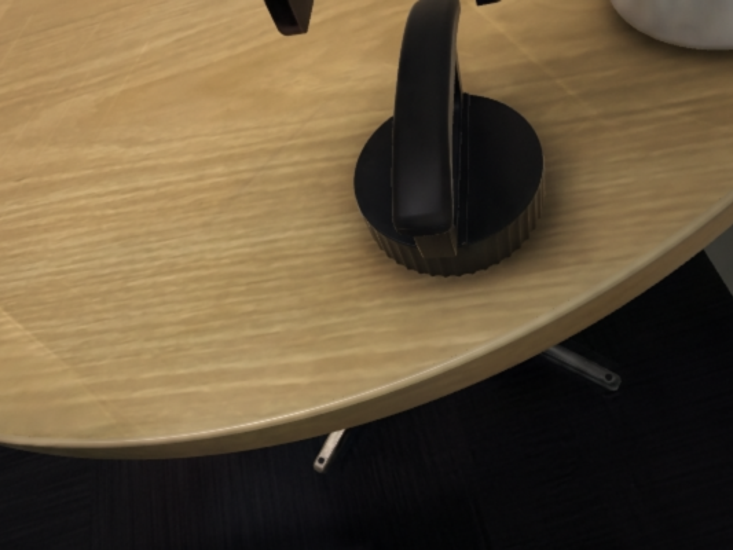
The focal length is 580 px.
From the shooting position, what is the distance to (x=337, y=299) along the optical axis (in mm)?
220

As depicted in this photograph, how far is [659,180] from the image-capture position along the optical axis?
0.21 metres

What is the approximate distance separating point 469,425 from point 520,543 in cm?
16.7

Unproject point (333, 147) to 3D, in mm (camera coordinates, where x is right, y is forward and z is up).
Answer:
(-14, 255, 55)

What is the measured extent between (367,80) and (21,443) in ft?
0.69

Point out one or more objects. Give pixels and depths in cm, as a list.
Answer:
- black bottle cap [454, 195]: 19.7 cm

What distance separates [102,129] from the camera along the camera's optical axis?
0.990 feet

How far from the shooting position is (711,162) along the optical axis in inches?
8.05

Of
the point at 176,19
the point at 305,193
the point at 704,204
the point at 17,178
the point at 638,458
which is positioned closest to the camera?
the point at 704,204

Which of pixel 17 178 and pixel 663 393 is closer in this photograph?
pixel 17 178

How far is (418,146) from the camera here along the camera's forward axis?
0.529 ft

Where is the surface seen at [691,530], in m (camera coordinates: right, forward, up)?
(0.403, 0.721, -0.317)

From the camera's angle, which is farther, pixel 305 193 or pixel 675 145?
pixel 305 193

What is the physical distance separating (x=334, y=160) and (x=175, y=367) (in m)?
0.11

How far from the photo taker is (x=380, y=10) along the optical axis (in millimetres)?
287

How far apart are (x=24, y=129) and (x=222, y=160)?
0.13 meters

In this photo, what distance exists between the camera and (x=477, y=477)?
815 mm

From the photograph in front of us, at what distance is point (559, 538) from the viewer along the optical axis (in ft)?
2.48
